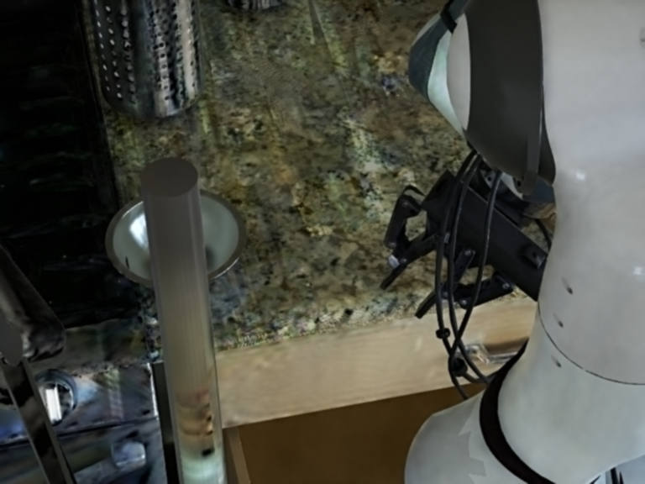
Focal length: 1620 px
> I'd like to know the distance between the point at (x=41, y=482) and the stove grate at (x=101, y=214). A rough figure will do. Answer in a sentence.
The stove grate at (x=101, y=214) lies at a distance from the point at (x=41, y=482) of about 28cm.
> please estimate depth for the silver utensil canister at (x=180, y=33)
A rough figure will do. Answer in a sentence.
The distance between the lens and the silver utensil canister at (x=180, y=33) is 174cm.
> Work out how far the stove grate at (x=101, y=214) is from the camera's viewpoint. A rough figure will do. Answer in a sentence.
The stove grate at (x=101, y=214) is at a depth of 168cm.
> Does the point at (x=359, y=295) appear closer to the camera than the point at (x=274, y=479) in this picture?
yes
